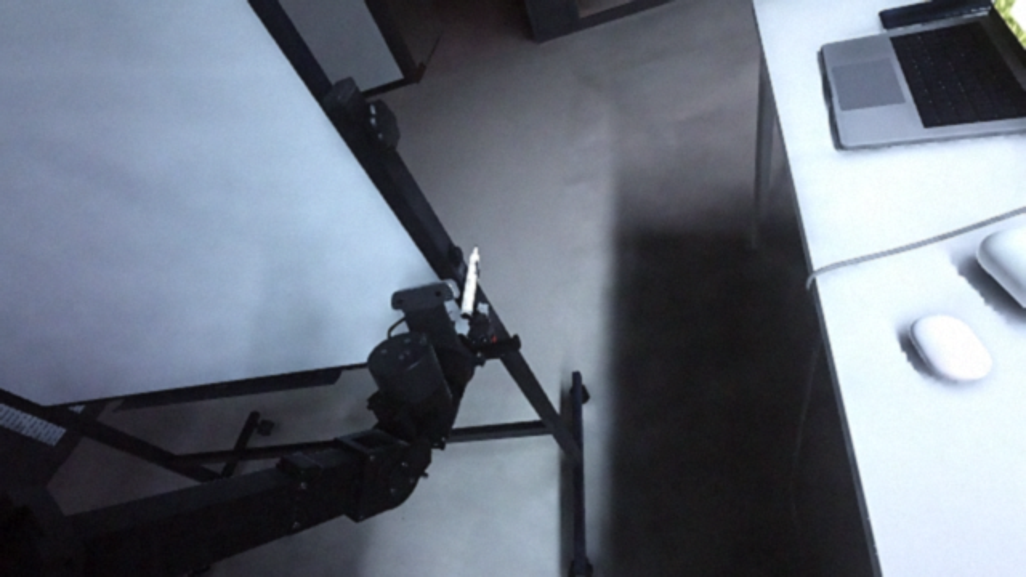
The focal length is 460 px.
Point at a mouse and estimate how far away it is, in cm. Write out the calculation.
Pixel: (946, 342)
Endpoints: (926, 364), (972, 331)
Size in pixels = √((972 - 926)² + (364 - 331)²) = 57 px
Physical size ≈ 5.5 cm
Depth = focal length · physical size / size in pixels = 460 · 5.5 / 57 = 44.4 cm
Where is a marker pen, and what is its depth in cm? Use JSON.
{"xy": [465, 310], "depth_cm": 62.0}
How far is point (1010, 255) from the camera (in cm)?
47.1
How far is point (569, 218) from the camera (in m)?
1.98
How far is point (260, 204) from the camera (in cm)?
57.9
